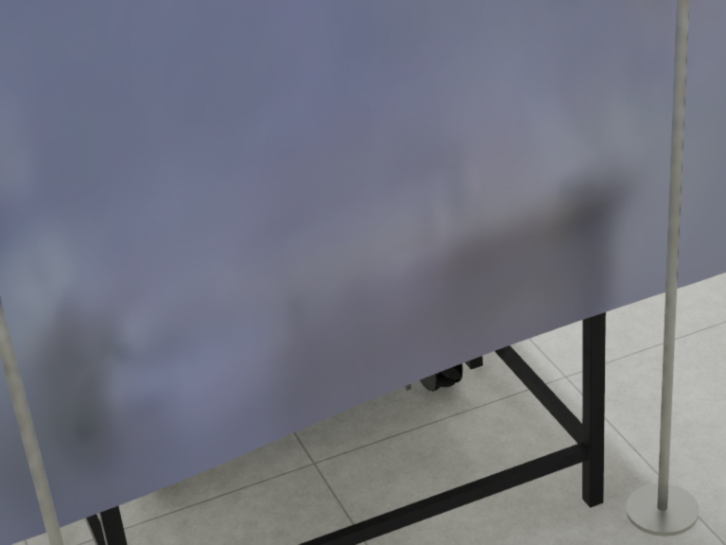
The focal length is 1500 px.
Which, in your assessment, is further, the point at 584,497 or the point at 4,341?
the point at 584,497

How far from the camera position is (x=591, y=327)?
271.1 cm

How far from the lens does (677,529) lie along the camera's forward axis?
2.87m

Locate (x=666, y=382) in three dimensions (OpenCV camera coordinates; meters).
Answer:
(0.555, 0.201, 2.741)

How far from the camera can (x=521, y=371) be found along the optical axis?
3.09 metres

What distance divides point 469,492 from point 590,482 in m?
0.27

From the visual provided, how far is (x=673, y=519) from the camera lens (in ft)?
9.48

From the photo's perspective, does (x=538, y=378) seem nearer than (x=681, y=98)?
No

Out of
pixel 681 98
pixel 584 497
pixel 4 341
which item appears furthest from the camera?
pixel 584 497

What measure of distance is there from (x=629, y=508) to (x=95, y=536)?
3.360 ft

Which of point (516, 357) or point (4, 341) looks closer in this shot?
point (4, 341)

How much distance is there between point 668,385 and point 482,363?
68.0 centimetres

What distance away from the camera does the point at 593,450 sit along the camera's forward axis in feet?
9.42

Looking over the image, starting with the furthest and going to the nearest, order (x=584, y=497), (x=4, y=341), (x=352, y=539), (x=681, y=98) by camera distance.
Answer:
(x=584, y=497)
(x=352, y=539)
(x=681, y=98)
(x=4, y=341)

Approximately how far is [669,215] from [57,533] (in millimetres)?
1136

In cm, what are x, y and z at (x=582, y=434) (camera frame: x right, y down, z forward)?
(42.2, 31.1, 288.0)

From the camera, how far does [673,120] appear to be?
2451mm

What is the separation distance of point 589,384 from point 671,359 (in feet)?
0.54

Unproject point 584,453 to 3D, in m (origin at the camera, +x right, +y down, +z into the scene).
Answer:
(0.425, 0.347, 2.874)

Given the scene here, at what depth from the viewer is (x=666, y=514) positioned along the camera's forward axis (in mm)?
2903

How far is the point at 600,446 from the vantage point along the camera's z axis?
2874 millimetres

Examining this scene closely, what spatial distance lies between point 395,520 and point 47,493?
0.77 metres

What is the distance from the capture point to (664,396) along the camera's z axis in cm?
276.1
